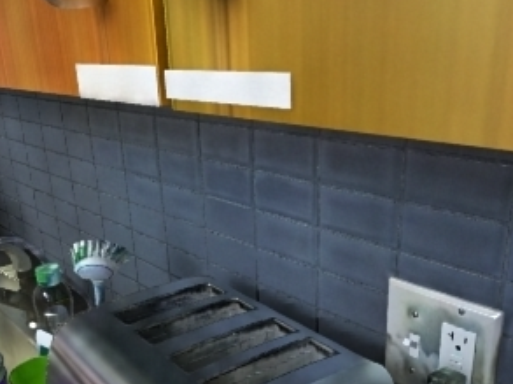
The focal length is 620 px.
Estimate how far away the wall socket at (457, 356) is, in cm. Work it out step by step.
Actual size ≈ 10.6 cm
Edge pixels: (386, 335), (496, 369)
Apparent size = √((496 − 386)² + (369 − 335)²) = 115 px
Depth = focal length × actual size / apparent size = 620 × 10.6 / 115 = 57.1 cm
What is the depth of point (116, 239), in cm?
104.5
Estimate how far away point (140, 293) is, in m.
0.72
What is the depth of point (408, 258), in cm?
56.6
